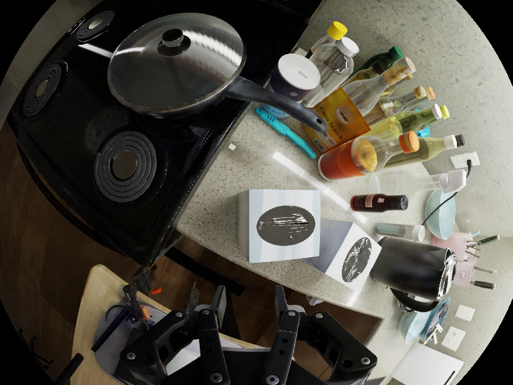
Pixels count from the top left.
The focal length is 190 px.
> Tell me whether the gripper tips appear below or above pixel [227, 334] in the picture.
Above.
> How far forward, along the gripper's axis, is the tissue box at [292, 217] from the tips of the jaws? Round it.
14 cm.
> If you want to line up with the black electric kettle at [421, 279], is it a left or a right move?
Right.
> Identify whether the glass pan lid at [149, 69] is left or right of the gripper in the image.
Left.
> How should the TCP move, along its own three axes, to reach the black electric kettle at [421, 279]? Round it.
Right by 39 cm, then down by 12 cm, then forward by 12 cm.
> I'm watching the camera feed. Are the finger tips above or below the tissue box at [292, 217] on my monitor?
Below.
